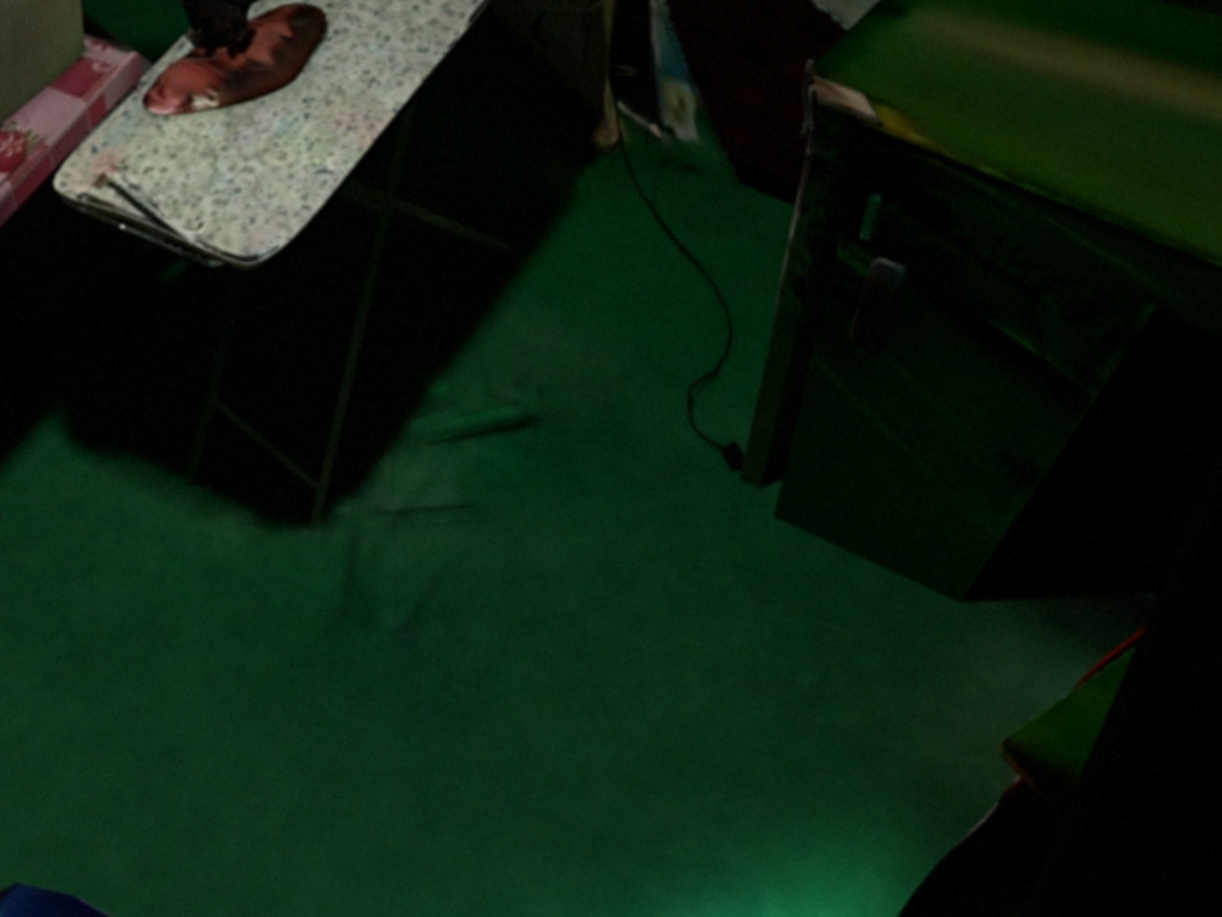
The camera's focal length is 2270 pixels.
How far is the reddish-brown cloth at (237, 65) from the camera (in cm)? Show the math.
Actual span ≈ 25.5 cm
Edges: (145, 108), (325, 26)
Apparent span = √((325 - 145)² + (108 - 26)²) = 198 px
Distance from the camera = focal length · actual span / apparent span = 2270 · 25.5 / 198 = 292.3 cm
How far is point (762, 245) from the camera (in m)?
3.659
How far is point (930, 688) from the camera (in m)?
3.108
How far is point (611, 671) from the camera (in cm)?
309.2
